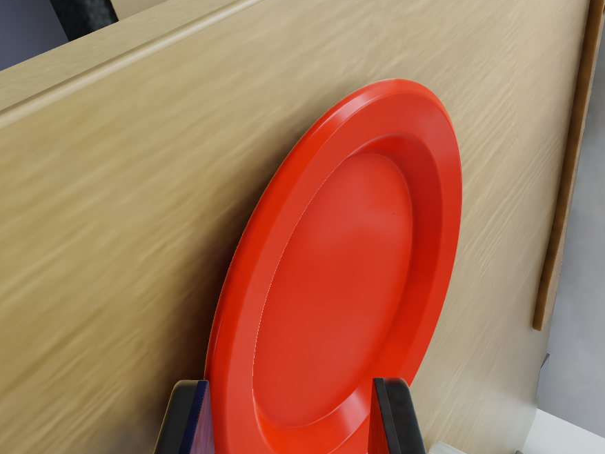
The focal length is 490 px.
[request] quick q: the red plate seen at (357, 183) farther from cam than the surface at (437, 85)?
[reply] No
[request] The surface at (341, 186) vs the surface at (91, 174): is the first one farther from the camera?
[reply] Yes
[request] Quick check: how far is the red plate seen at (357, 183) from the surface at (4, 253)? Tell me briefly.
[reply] Straight line: 10.0 centimeters.
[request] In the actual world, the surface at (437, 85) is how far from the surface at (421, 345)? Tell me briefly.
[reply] Approximately 10.5 centimeters.
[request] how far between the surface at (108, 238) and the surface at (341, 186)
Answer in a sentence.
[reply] The distance is about 7.3 centimeters.
